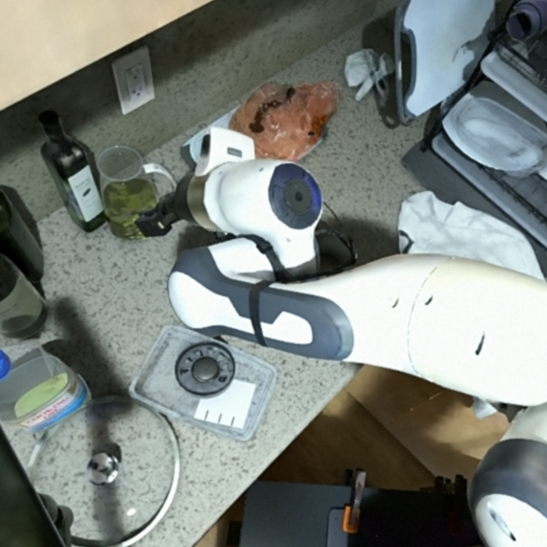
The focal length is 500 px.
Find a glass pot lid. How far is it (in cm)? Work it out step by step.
Pixel: (88, 472)
Endpoints: (74, 411), (148, 533)
Size in pixels = sqrt((148 - 74)^2 + (533 - 411)^2) = 143 px
Actual size: about 22.3 cm
Depth = focal length * actual size / size in pixels = 500 * 22.3 / 143 = 78.0 cm
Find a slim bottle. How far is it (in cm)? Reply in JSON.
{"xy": [60, 150], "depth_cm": 76.7}
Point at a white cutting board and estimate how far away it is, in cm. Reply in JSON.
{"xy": [461, 4], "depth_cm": 99.3}
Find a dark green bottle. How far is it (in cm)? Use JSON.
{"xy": [10, 296], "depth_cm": 73.5}
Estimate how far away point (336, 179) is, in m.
1.124
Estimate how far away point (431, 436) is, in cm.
146.7
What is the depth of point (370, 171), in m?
1.154
